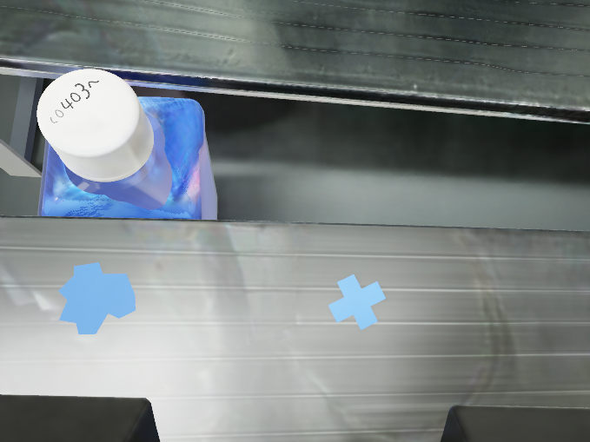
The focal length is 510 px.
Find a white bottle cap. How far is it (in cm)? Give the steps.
Location: (110, 135)
Edges: (56, 152), (137, 98)
Apparent size = √((137 - 56)² + (152 - 98)²) = 97 px
Actual size ≈ 3.8 cm
Distance from the camera = focal length · actual size / apparent size = 510 · 3.8 / 97 = 20.0 cm
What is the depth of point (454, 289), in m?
0.240
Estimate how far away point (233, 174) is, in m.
0.400
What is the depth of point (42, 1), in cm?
24.4
